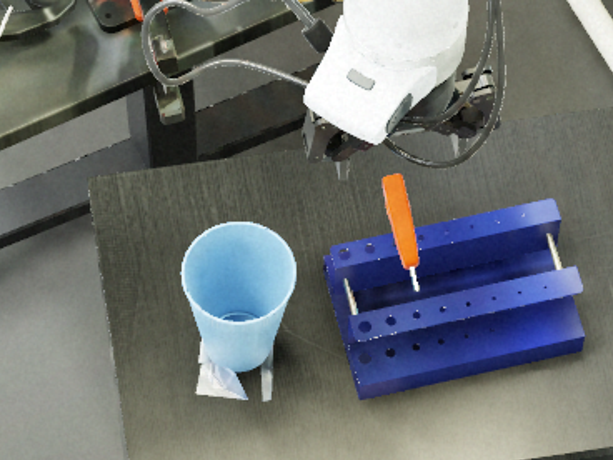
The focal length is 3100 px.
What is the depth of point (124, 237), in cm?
260.8
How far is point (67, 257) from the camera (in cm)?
367.2
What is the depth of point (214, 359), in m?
2.54
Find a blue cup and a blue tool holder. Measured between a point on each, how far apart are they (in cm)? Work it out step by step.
Blue cup: pixel (230, 315), depth: about 257.0 cm
Blue tool holder: pixel (515, 309), depth: about 254.5 cm
Gap across the image: about 23.5 cm
Depth gap = 257.0 - 254.5 = 2.5 cm
Straight-line distance = sqrt(gap across the image^2 + depth gap^2) = sqrt(23.5^2 + 2.5^2) = 23.6 cm
